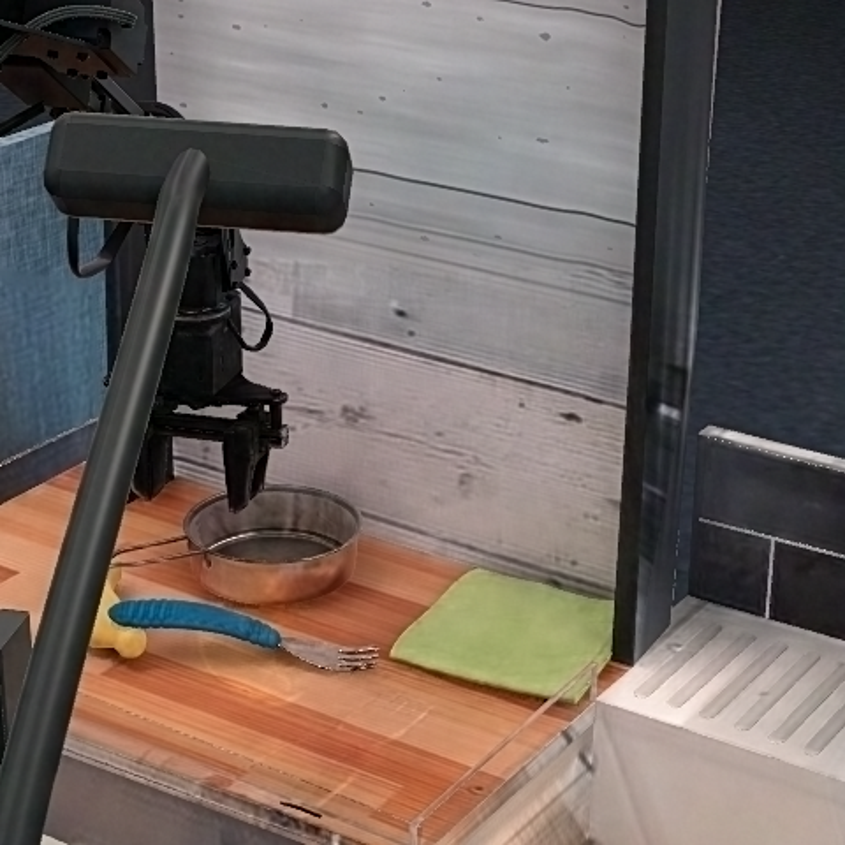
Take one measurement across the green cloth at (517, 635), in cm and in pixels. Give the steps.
Actual size ≈ 10.5 cm
Edge pixels: (424, 613), (609, 658)
Size in pixels = √((609 − 424)² + (658 − 613)²) = 190 px
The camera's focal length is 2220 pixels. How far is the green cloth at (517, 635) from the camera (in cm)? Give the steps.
Distance from the camera = focal length × actual size ÷ size in pixels = 2220 × 10.5 ÷ 190 = 122.7 cm
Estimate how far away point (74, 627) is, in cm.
49.8
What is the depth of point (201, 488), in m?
1.320
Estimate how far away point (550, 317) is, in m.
1.158
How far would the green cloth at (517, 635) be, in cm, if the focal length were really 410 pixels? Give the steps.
Distance from the camera = focal length × actual size ÷ size in pixels = 410 × 10.5 ÷ 190 = 22.7 cm
